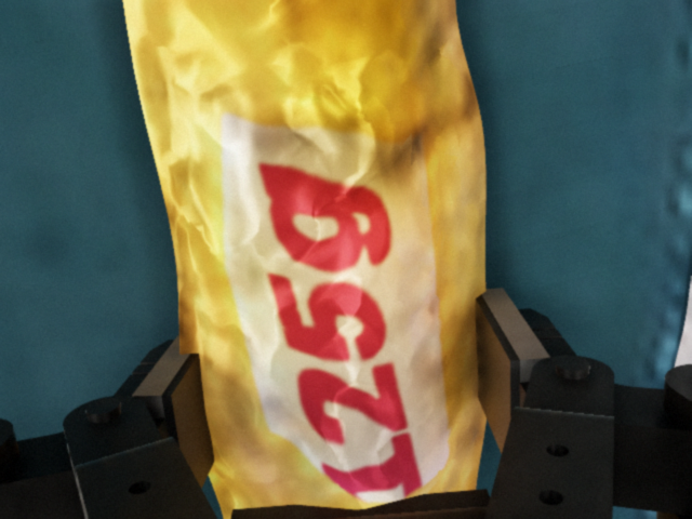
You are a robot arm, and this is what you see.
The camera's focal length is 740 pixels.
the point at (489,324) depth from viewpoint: 13.5 centimeters
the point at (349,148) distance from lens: 11.6 centimeters
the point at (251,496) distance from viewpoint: 14.0 centimeters
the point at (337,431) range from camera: 13.0 centimeters
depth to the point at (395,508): 8.8 centimeters
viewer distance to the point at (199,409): 13.1 centimeters
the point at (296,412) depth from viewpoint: 12.9 centimeters
